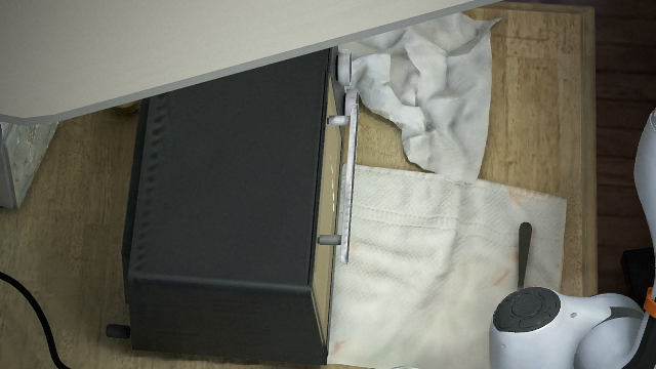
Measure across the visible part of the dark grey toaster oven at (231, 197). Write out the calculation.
Actual span: about 25.6 cm
Edge pixels: (129, 189), (352, 207)
Apparent span = sqrt((352 - 129)^2 + (207 - 189)^2) = 224 px
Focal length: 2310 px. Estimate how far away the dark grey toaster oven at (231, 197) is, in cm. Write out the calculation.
Depth = focal length * actual span / apparent span = 2310 * 25.6 / 224 = 264.0 cm
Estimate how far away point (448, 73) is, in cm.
287.9
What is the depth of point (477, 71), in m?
2.86
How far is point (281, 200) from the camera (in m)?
2.57
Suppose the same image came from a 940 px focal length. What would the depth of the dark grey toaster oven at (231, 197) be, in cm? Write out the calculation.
Depth = focal length * actual span / apparent span = 940 * 25.6 / 224 = 107.4 cm
